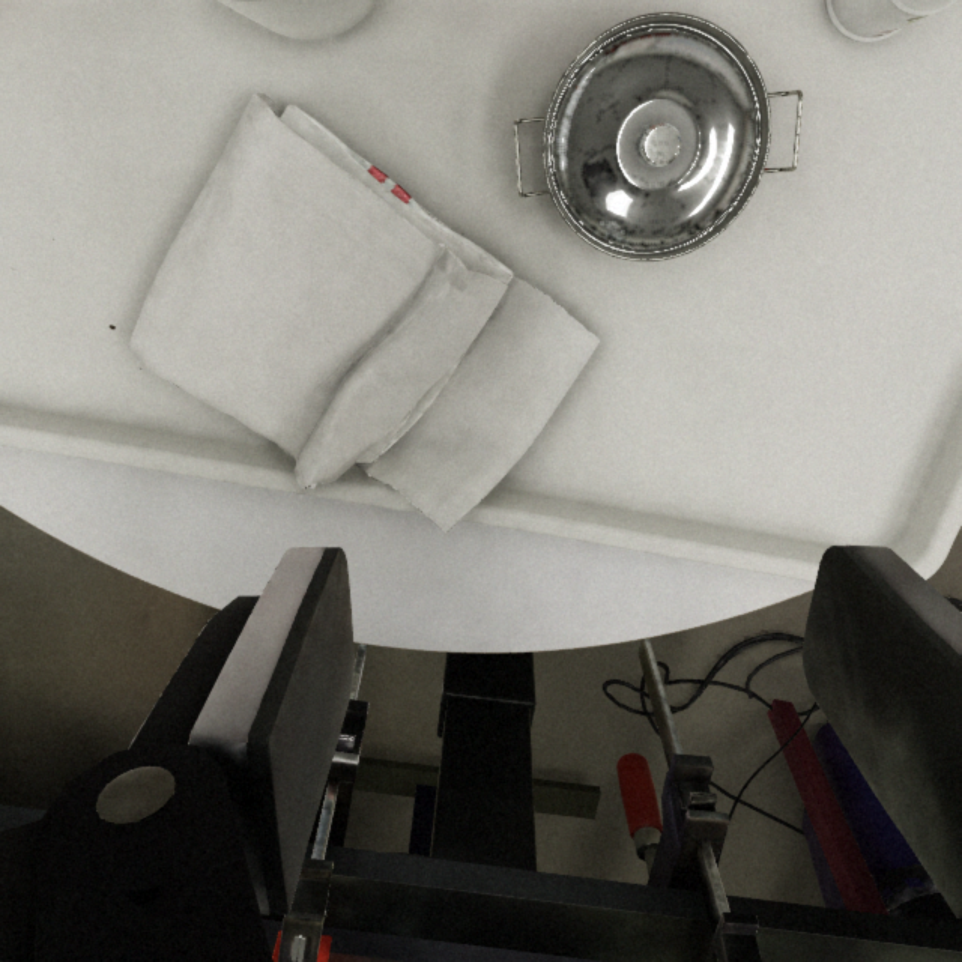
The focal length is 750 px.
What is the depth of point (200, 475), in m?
0.41
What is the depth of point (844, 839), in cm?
113.4
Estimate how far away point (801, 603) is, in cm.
132.6
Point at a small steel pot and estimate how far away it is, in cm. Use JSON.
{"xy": [668, 17], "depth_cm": 30.9}
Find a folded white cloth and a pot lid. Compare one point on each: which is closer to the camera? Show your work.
Folded white cloth: pixel (319, 356), depth ≈ 39.0 cm
Pot lid: pixel (635, 145), depth ≈ 32.2 cm
Compare the depths: 32.2 < 39.0
Closer: pot lid
